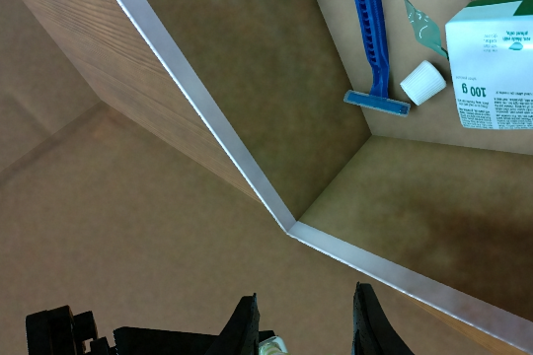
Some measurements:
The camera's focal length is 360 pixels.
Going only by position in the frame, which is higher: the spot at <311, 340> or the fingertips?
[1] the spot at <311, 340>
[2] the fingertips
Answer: 2
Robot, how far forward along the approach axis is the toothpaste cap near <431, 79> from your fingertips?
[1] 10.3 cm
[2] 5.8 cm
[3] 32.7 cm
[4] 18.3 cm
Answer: 1
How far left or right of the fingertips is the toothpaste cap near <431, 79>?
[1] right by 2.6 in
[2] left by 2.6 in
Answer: 1
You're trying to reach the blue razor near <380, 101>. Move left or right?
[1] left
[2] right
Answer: 2
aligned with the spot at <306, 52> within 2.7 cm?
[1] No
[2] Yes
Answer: 1
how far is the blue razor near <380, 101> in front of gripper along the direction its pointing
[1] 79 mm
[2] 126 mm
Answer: 2
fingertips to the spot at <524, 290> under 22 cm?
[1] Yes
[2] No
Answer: 1
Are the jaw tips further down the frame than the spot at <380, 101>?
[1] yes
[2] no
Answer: 1
